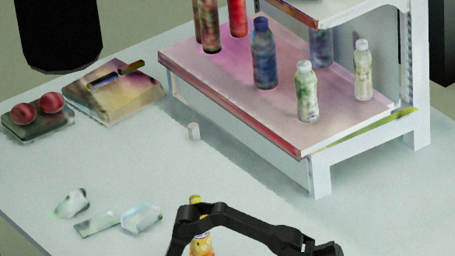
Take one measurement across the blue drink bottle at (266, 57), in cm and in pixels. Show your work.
Actual size ~ 7.2 cm
Edges: (251, 59), (276, 57)
Apparent size = sqrt((276 - 251)**2 + (59 - 57)**2) = 25 px
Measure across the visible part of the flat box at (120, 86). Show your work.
Actual size ~ 22.5 cm
Edges: (80, 108), (145, 73)
Apparent size = sqrt((145 - 80)**2 + (108 - 73)**2) = 74 px
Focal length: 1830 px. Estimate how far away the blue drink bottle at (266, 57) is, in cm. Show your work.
Distance = focal length * actual size / apparent size = 1830 * 7.2 / 25 = 527.0 cm
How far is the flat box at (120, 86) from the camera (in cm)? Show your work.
Distance = focal length * actual size / apparent size = 1830 * 22.5 / 74 = 556.4 cm
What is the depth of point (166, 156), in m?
5.207
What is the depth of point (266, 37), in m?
5.039
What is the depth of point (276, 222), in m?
4.929
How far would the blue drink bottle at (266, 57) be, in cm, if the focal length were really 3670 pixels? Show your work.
Distance = focal length * actual size / apparent size = 3670 * 7.2 / 25 = 1057.0 cm
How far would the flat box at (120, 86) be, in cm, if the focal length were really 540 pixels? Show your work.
Distance = focal length * actual size / apparent size = 540 * 22.5 / 74 = 164.2 cm
